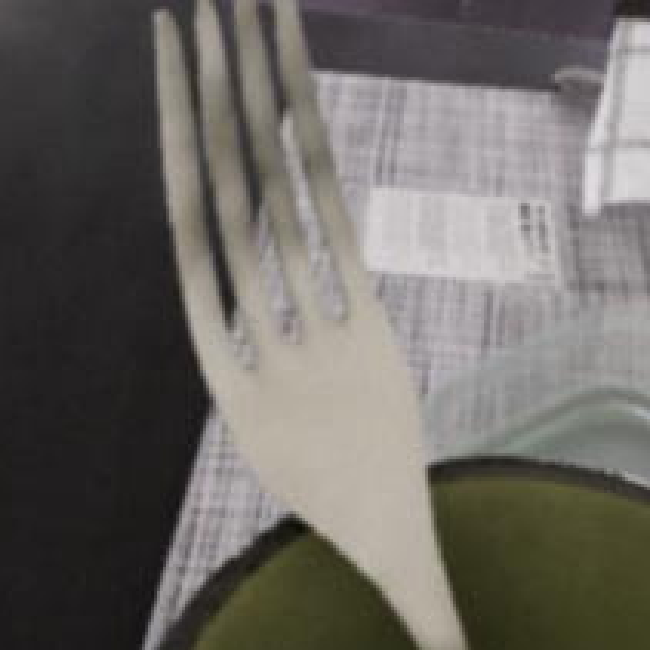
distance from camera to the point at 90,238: 37.3 centimeters
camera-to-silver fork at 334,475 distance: 14.5 centimeters
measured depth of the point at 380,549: 14.5 centimeters
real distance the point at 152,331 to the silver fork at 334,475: 20.3 centimeters
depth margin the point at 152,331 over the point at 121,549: 5.6 centimeters
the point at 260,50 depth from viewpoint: 12.4 centimeters
